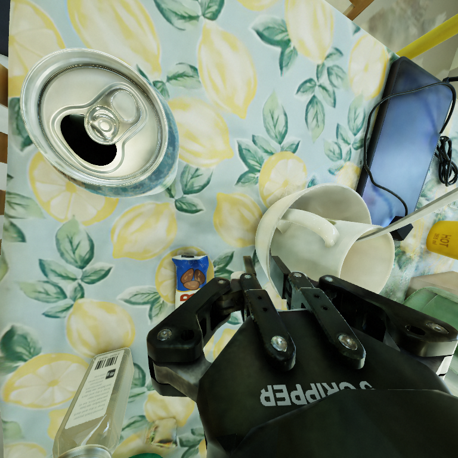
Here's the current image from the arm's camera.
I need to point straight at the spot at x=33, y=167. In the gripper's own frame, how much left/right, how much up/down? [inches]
Left: 8.3 inches, up: 3.6 inches.

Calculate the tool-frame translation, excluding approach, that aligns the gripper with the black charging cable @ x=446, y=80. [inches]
Right: 12.6 inches, up: 9.3 inches.

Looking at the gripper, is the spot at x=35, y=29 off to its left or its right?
Left.

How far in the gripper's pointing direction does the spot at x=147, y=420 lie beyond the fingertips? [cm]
3.3 centimeters.

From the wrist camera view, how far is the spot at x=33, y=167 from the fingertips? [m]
0.232 meters.

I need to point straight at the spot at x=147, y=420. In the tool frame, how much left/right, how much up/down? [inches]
Left: 5.8 inches, down: 10.2 inches.

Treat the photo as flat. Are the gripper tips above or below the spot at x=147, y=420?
Above.

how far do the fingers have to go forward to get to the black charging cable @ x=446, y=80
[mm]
167 millimeters.

